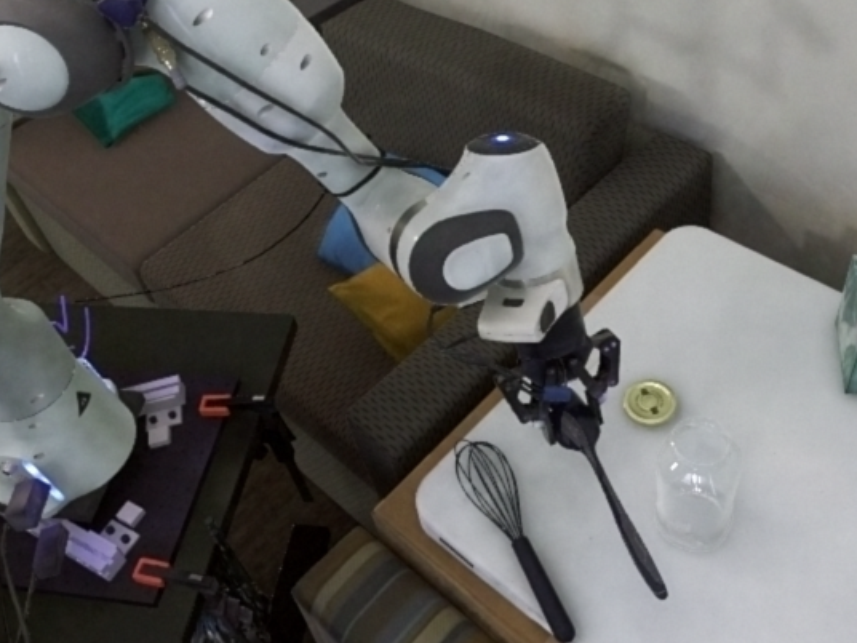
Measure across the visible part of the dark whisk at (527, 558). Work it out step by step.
True size ≈ 26.1 cm
Edges: (467, 439), (569, 642)
Apparent size = √((569 − 467)² + (642 − 439)²) = 227 px
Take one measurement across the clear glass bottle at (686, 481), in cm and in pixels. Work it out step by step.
True size ≈ 8.0 cm
Edges: (655, 476), (735, 490)
Apparent size = √((735 − 655)² + (490 − 476)²) = 81 px
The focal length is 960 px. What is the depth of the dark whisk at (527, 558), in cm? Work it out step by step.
Depth = focal length × true size ÷ apparent size = 960 × 26.1 ÷ 227 = 110.4 cm
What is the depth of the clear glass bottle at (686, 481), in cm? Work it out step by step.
Depth = focal length × true size ÷ apparent size = 960 × 8.0 ÷ 81 = 94.8 cm
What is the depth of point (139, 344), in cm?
133.2
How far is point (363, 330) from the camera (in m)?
1.660
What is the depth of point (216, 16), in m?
0.705
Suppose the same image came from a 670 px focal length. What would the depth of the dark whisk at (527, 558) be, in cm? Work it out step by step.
Depth = focal length × true size ÷ apparent size = 670 × 26.1 ÷ 227 = 77.0 cm
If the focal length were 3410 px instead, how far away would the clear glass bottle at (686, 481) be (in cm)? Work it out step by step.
Depth = focal length × true size ÷ apparent size = 3410 × 8.0 ÷ 81 = 336.8 cm
